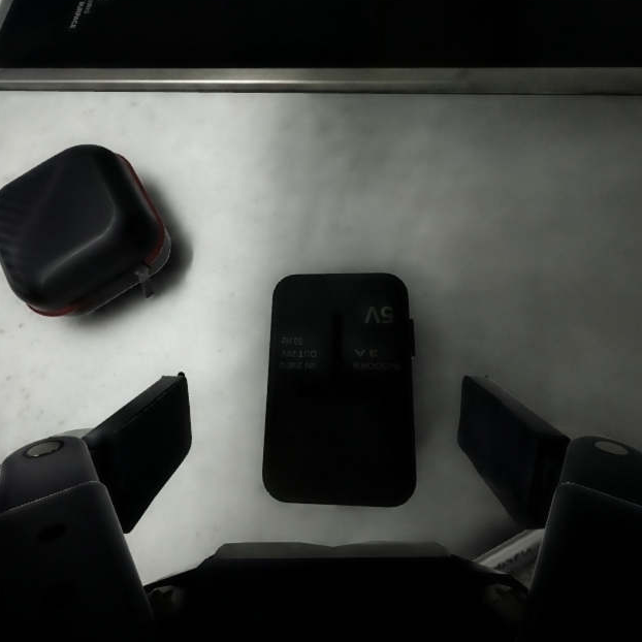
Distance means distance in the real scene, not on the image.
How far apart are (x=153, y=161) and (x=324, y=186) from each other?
0.100 m

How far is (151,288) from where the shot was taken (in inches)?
6.54

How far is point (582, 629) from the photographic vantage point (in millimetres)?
27

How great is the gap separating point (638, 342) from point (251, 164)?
0.201m

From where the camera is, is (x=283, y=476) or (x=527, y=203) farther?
(x=527, y=203)

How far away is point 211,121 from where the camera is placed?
195mm

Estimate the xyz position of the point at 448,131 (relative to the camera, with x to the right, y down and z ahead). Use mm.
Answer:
(67, -99, 179)

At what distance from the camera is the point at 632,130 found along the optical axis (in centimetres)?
16.9

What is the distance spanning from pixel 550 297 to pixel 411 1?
186 mm

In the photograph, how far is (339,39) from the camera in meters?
0.194

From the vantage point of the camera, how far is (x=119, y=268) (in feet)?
0.496

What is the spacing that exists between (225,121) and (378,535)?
22.2 centimetres

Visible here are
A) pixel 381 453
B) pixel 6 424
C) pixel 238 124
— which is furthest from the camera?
pixel 238 124

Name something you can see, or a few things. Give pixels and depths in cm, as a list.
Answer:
- black case (87, 195): 14.8 cm

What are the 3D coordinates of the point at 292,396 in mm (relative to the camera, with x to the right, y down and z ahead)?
(-9, 25, 111)

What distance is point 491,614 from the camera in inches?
1.40

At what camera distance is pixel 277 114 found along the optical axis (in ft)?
0.630
